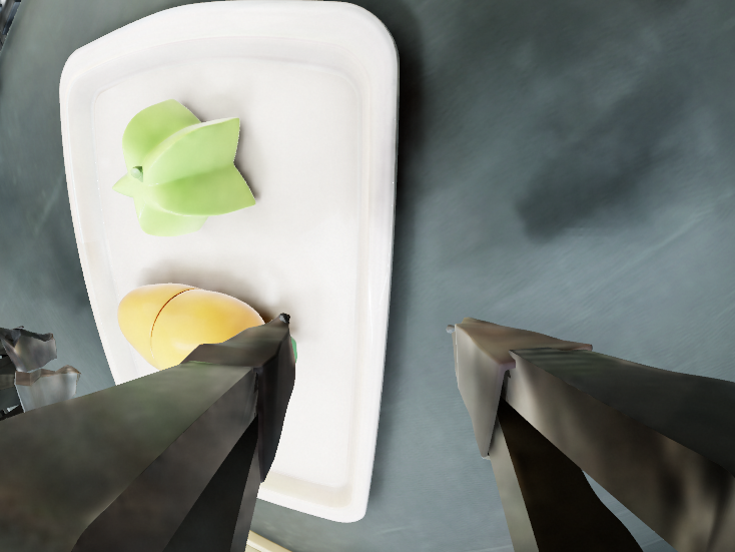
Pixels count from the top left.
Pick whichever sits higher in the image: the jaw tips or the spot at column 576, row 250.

The spot at column 576, row 250 is higher in the image.

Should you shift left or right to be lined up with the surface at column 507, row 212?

Right for the surface at column 507, row 212.

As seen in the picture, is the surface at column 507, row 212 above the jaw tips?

Yes.

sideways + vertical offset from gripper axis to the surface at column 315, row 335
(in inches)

It's 0.7 in to the left and 1.2 in down.

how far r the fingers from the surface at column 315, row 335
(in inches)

My estimate: 2.3 in.

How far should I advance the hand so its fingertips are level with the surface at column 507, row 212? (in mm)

28 mm from the fingertips.

